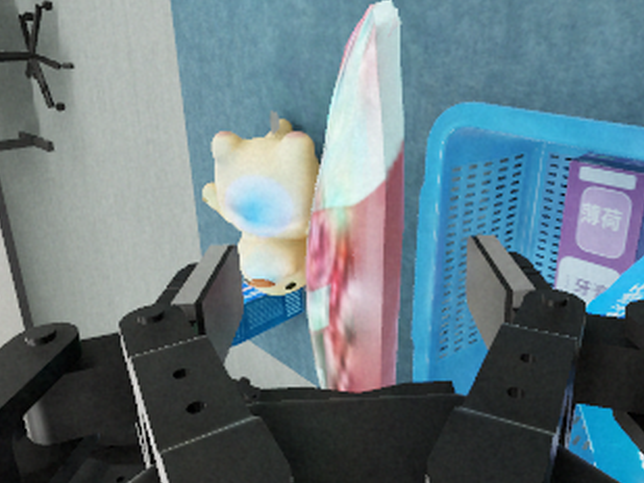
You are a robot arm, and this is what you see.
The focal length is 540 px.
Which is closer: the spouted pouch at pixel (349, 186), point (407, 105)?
Closer: the spouted pouch at pixel (349, 186)
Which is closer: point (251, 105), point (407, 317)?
Closer: point (407, 317)
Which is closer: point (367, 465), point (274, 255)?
Closer: point (367, 465)
